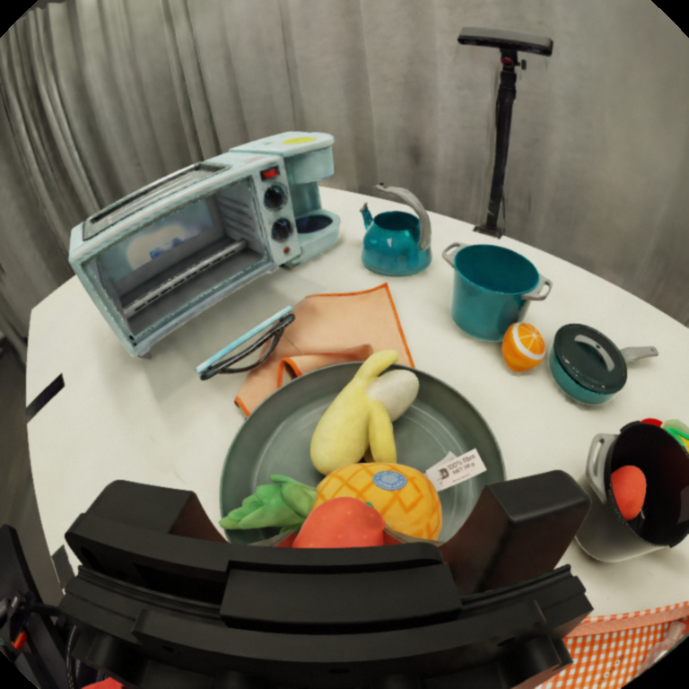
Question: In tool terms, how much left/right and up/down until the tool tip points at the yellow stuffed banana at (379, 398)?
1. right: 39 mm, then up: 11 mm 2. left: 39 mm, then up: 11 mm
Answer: 1. right: 39 mm, then up: 11 mm

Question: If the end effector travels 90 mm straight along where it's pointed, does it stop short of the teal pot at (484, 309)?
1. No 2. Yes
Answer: 2. Yes

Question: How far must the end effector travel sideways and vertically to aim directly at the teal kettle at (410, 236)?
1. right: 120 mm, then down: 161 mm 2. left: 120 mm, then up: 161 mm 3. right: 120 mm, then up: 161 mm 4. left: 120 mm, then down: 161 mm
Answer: 3. right: 120 mm, then up: 161 mm

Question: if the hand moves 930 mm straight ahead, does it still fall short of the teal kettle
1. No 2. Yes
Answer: 1. No

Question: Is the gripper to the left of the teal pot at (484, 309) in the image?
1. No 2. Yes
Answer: 2. Yes

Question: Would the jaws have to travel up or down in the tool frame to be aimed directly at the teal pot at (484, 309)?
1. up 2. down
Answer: 1. up

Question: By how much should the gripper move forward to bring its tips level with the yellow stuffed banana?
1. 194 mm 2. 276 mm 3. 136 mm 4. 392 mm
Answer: 3. 136 mm

